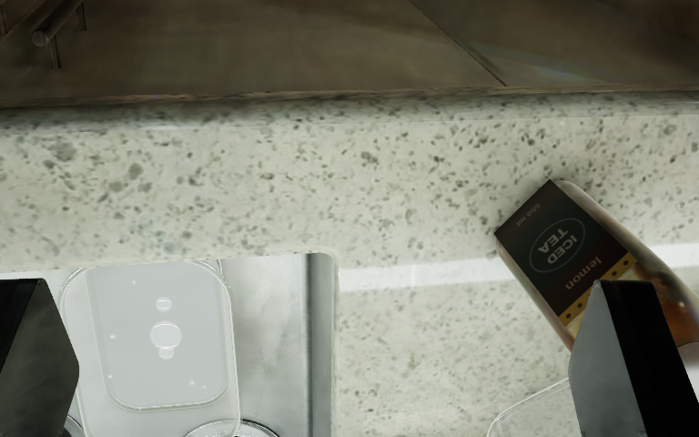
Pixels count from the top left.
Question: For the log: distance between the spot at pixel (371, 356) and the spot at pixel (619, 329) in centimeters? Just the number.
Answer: 41.9

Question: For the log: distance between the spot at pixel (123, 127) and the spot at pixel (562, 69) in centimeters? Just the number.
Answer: 37.3

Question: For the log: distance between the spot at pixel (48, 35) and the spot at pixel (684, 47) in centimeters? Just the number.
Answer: 54.7

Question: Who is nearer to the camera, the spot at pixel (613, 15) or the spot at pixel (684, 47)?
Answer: spot at pixel (684, 47)

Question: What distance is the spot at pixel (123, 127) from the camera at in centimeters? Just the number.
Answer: 40.9

